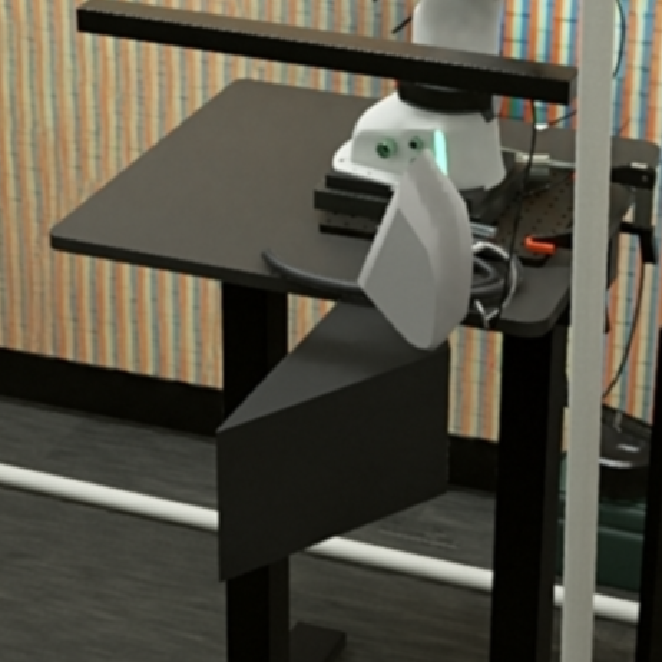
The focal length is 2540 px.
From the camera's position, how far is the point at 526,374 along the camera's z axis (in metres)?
3.42

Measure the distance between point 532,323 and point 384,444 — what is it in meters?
0.24

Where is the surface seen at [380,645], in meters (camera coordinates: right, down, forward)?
(0.081, 0.515, 4.153)

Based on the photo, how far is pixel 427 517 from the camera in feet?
14.82

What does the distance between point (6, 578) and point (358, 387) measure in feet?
5.09

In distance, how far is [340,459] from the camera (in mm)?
2965

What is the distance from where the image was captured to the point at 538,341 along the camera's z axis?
3391mm

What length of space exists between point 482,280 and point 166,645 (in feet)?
4.10

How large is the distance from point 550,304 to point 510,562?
1.891 ft

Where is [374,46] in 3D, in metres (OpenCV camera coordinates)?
(0.050, -0.324, 2.901)

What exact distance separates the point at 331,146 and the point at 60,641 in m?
1.08

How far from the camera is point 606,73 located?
2.44 meters

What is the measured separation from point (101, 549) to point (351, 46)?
5.655 feet

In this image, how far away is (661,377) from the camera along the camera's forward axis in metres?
3.09

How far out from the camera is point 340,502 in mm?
2992

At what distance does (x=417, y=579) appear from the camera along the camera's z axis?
4333 mm

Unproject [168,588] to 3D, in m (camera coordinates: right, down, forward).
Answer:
(-0.276, 0.436, 4.305)

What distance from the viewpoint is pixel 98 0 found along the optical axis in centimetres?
303.5
